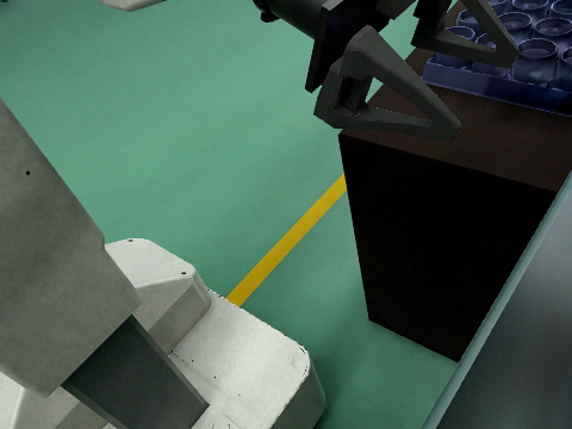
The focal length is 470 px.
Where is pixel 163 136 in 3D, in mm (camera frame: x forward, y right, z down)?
(1997, -506, -324)

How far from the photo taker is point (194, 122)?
6.635 ft

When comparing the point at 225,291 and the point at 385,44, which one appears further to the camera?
the point at 225,291

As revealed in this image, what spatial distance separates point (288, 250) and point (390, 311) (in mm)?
415

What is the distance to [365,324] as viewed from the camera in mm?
1209

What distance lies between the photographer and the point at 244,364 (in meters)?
0.94

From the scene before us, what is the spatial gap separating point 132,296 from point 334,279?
0.77 metres

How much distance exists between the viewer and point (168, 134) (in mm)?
2002

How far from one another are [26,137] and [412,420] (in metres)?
0.93

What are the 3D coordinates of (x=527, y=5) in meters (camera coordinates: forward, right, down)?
(0.831, 0.431, -0.374)

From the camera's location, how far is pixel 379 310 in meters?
1.14

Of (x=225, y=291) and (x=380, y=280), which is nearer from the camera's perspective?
(x=380, y=280)

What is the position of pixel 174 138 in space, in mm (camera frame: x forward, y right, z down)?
(1968, -456, -310)

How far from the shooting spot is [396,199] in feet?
2.66

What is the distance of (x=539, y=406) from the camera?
0.26 meters

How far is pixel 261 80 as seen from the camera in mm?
2143

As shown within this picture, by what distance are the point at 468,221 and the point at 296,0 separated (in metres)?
0.54

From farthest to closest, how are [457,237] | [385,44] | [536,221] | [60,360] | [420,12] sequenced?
[457,237] > [536,221] > [60,360] > [420,12] > [385,44]

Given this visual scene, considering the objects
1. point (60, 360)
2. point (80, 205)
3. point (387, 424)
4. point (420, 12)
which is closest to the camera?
point (420, 12)

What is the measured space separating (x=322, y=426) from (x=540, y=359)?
0.88m

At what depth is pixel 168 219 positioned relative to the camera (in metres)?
1.64

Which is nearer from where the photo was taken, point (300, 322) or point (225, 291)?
point (300, 322)

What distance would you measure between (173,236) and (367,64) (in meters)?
1.40
